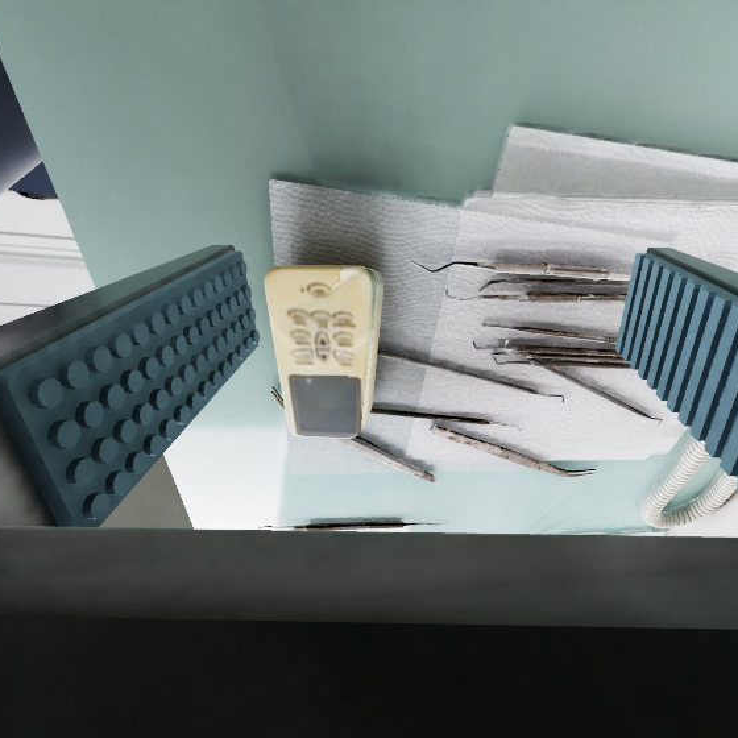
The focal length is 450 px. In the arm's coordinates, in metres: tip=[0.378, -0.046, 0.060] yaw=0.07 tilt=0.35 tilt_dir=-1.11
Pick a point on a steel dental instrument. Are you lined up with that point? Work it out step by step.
Steel dental instrument: pixel (567, 297)
Spot straight below the gripper: (401, 139)
Error right in the image ≈ 0.086 m
Error up in the image ≈ -0.080 m
Image right, in the arm's axes = (cos(yaw), sin(yaw)) = (cos(0.07), sin(0.07)) = (0.998, 0.070)
Image up, in the arm's axes = (-sin(yaw), cos(yaw)) = (-0.070, 0.998)
Move = error right × image right + error up × image up = 0.086 × (0.998, 0.070) + (-0.080) × (-0.070, 0.998) = (0.091, -0.074) m
Target = tip + move = (0.378, -0.046) + (0.091, -0.074) = (0.469, -0.120) m
Length of the move = √(0.091² + (-0.074)²) = 0.117 m
Lined up (within 0.02 m)? 0.117 ≥ 0.02, so no
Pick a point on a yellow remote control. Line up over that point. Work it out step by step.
Yellow remote control: pixel (316, 334)
Spot straight below the gripper: (401, 139)
Error right in the image ≈ -0.046 m
Error up in the image ≈ -0.077 m
Image right, in the arm's axes = (cos(yaw), sin(yaw)) = (cos(0.07), sin(0.07)) = (0.998, 0.070)
Image up, in the arm's axes = (-sin(yaw), cos(yaw)) = (-0.070, 0.998)
Move = error right × image right + error up × image up = -0.046 × (0.998, 0.070) + (-0.077) × (-0.070, 0.998) = (-0.041, -0.080) m
Target = tip + move = (0.378, -0.046) + (-0.041, -0.080) = (0.337, -0.126) m
Length of the move = √((-0.041)² + (-0.080)²) = 0.090 m
Lined up to begin with (within 0.02 m)? 0.090 ≥ 0.02, so no
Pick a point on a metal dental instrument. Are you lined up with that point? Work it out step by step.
Metal dental instrument: pixel (438, 368)
Spot straight below the gripper: (401, 139)
Error right in the image ≈ 0.017 m
Error up in the image ≈ -0.128 m
Image right, in the arm's axes = (cos(yaw), sin(yaw)) = (cos(0.07), sin(0.07)) = (0.998, 0.070)
Image up, in the arm's axes = (-sin(yaw), cos(yaw)) = (-0.070, 0.998)
Move = error right × image right + error up × image up = 0.017 × (0.998, 0.070) + (-0.128) × (-0.070, 0.998) = (0.026, -0.127) m
Target = tip + move = (0.378, -0.046) + (0.026, -0.127) = (0.404, -0.173) m
Length of the move = √(0.026² + (-0.127)²) = 0.130 m
Lined up (within 0.02 m)? 0.130 ≥ 0.02, so no
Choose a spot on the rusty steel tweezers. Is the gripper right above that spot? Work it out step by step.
Rusty steel tweezers: pixel (542, 465)
Spot straight below the gripper: (401, 139)
Error right in the image ≈ 0.106 m
Error up in the image ≈ -0.250 m
Image right, in the arm's axes = (cos(yaw), sin(yaw)) = (cos(0.07), sin(0.07)) = (0.998, 0.070)
Image up, in the arm's axes = (-sin(yaw), cos(yaw)) = (-0.070, 0.998)
Move = error right × image right + error up × image up = 0.106 × (0.998, 0.070) + (-0.250) × (-0.070, 0.998) = (0.123, -0.242) m
Target = tip + move = (0.378, -0.046) + (0.123, -0.242) = (0.501, -0.288) m
Length of the move = √(0.123² + (-0.242)²) = 0.271 m
Lined up (within 0.02 m)? 0.271 ≥ 0.02, so no
